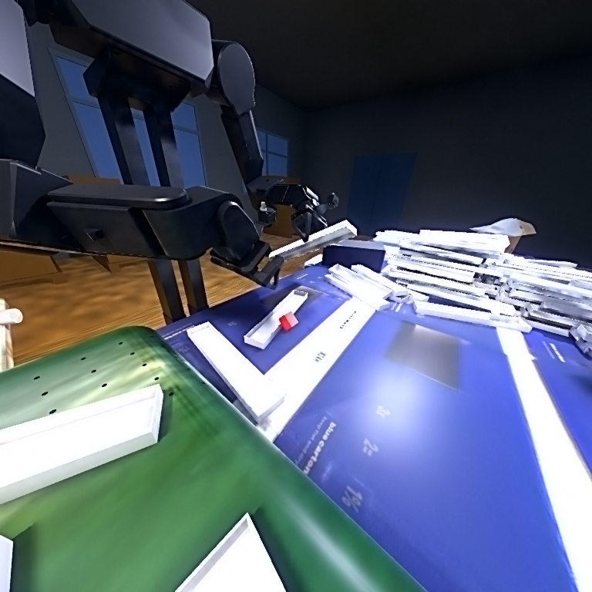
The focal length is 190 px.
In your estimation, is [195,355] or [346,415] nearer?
[346,415]

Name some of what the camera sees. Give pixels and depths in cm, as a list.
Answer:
- long white box [260,336]: 49.9 cm

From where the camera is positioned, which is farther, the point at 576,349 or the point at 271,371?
the point at 576,349

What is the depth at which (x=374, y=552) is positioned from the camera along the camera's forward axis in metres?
0.14

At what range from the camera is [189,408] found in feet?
0.70

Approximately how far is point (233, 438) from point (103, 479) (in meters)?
0.10

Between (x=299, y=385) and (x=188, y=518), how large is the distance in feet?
0.82

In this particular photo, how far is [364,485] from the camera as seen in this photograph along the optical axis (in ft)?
0.82

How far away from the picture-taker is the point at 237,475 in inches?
6.45

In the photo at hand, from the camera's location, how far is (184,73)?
435 millimetres

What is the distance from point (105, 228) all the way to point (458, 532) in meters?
0.53

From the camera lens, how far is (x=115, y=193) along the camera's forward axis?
21.5 centimetres

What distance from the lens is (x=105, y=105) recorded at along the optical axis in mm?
458

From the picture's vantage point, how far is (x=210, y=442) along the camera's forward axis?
0.18 m

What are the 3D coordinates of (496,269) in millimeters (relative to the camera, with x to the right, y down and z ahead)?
(770, -102, 749)

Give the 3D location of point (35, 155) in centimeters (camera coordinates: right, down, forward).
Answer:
(-40.3, -21.7, 30.1)

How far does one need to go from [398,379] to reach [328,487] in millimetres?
240

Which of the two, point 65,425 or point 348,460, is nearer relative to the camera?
point 65,425
